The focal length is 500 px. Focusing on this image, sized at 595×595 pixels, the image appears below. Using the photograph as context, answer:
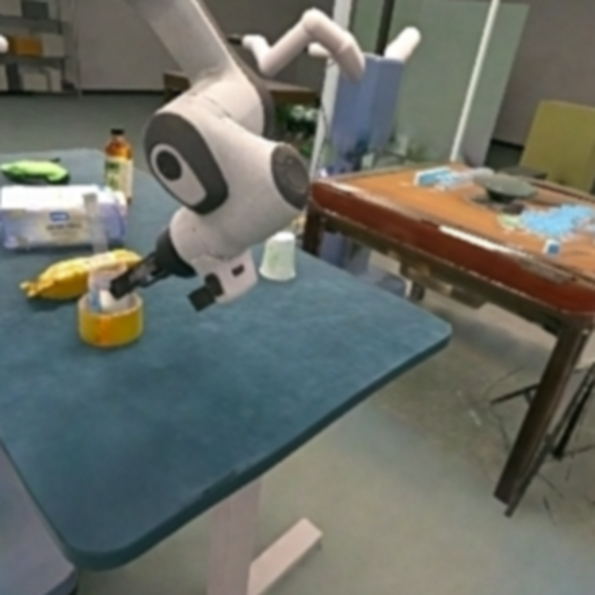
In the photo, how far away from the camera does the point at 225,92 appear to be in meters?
0.531

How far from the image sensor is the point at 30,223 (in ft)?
3.165

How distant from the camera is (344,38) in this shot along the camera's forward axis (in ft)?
5.983

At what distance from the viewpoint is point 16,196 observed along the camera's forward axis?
98.4 cm

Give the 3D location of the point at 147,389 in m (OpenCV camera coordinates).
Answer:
(-0.204, 0.122, 0.677)

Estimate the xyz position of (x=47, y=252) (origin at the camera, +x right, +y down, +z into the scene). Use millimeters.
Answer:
(-502, -93, 995)

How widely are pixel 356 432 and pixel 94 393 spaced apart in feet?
4.014

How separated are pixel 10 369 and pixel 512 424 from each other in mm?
1733

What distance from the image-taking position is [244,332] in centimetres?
82.9

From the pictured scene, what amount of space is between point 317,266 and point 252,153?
0.616 metres

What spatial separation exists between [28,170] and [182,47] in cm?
100.7

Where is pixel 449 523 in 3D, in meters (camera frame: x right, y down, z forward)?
(0.437, 0.648, 1.452)

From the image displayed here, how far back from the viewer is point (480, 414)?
1.906 m

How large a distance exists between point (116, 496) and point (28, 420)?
0.544 ft

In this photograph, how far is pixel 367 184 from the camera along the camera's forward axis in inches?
70.65

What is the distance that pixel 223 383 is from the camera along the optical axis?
708 millimetres

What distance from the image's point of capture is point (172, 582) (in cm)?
120.4

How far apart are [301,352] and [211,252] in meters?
0.283
